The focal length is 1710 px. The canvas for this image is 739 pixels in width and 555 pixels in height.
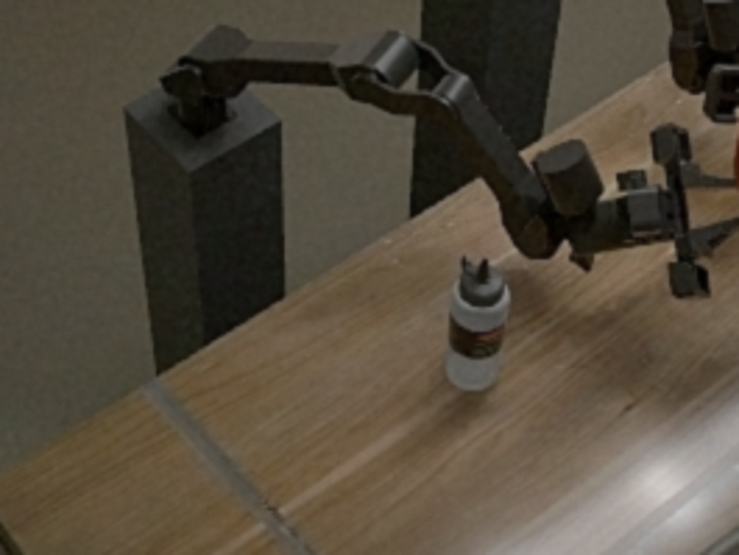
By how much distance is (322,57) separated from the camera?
190.8 cm

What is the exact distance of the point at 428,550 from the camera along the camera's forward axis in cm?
175.9

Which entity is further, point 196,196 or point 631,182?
point 196,196

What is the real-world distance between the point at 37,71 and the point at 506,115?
48.63 inches

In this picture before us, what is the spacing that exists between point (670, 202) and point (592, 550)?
38.1cm

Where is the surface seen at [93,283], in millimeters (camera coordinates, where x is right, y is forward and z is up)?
(-489, 3058, -9)

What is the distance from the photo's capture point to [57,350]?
296.8 cm

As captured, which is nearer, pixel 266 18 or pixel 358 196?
pixel 358 196

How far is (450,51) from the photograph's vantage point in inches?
95.71

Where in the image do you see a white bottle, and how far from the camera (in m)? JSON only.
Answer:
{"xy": [489, 305], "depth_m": 1.766}

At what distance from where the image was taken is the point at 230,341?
75.37 inches

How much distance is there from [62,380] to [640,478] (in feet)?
4.507

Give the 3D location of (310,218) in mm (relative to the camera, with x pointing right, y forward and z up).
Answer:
(-108, 3160, 109)

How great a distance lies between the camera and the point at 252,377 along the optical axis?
188.5 centimetres

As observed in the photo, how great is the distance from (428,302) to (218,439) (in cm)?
29.2

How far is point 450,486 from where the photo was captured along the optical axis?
180.6 centimetres

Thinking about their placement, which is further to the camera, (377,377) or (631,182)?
(377,377)

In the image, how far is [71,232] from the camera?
123.12 inches
